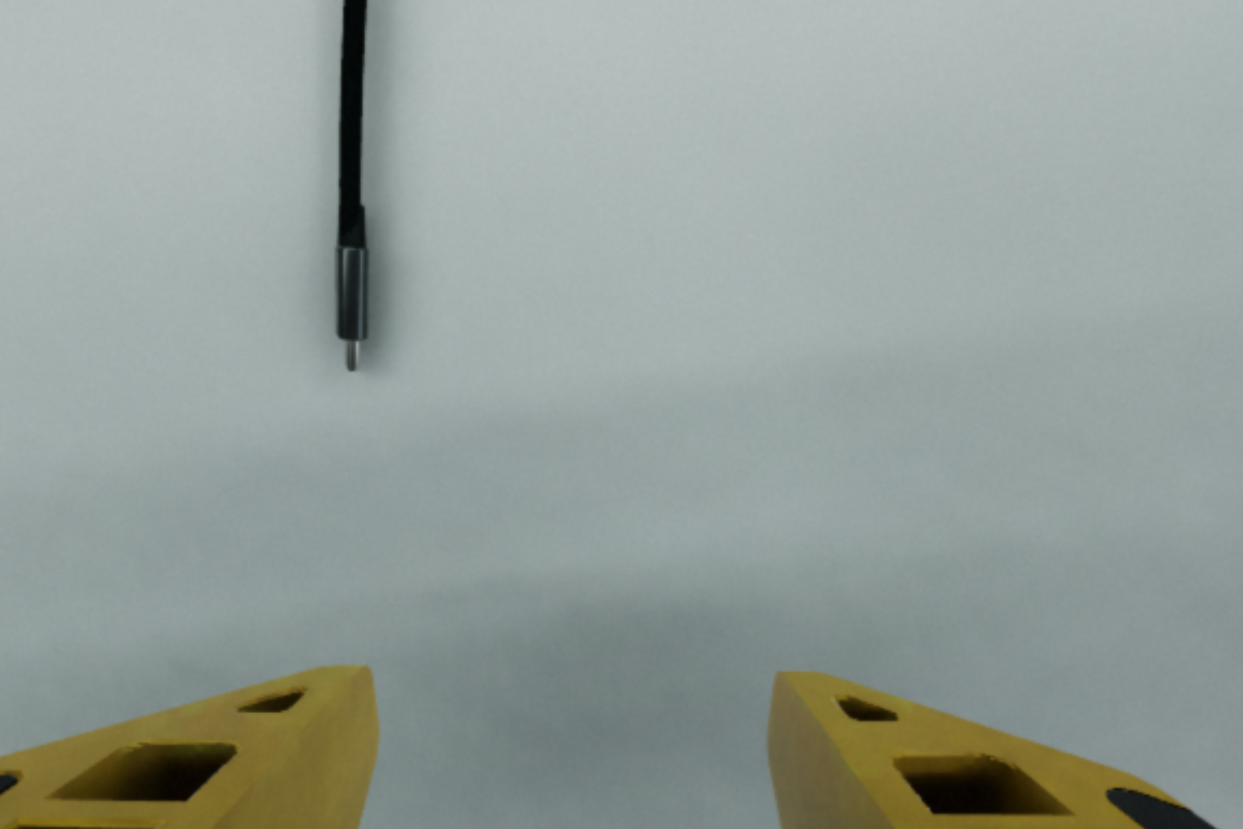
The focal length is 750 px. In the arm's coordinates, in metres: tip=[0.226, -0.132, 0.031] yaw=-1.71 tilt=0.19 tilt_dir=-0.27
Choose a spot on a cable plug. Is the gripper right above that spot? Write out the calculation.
Cable plug: pixel (344, 283)
Where the gripper would land: (574, 482)
Gap right in the image ≈ -0.046 m
Gap up in the image ≈ 0.046 m
Image right, in the arm's axes = (cos(yaw), sin(yaw)) = (cos(-1.71), sin(-1.71)) = (-0.139, -0.990)
Image up, in the arm's axes = (-sin(yaw), cos(yaw)) = (0.990, -0.139)
Move = gap right × image right + gap up × image up = -0.046 × (-0.139, -0.990) + 0.046 × (0.990, -0.139) = (0.052, 0.039) m
New position = tip + move = (0.226, -0.132) + (0.052, 0.039) = (0.278, -0.093) m
Distance to move = √(0.052² + 0.039²) = 0.065 m
Lined up (within 0.02 m)? 0.065 ≥ 0.02, so no
